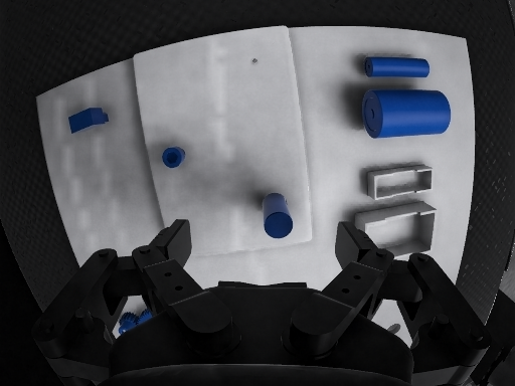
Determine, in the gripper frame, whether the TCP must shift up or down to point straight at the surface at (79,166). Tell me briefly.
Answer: The gripper should go up.
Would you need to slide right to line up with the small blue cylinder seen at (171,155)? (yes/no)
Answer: no
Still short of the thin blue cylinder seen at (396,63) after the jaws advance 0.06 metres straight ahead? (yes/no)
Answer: no
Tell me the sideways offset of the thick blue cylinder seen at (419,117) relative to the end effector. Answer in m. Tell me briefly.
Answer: Maybe 0.101 metres right.
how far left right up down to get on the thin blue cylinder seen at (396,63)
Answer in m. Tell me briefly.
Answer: Slide 0.092 metres right and 0.110 metres up.
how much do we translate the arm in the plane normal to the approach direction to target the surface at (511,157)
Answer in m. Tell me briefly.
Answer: Go 0.270 metres right and 0.050 metres up.
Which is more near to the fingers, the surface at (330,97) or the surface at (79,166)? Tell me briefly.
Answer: The closer one is the surface at (330,97).
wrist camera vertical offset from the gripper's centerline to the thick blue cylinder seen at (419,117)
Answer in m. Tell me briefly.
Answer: Target offset 0.073 metres up.
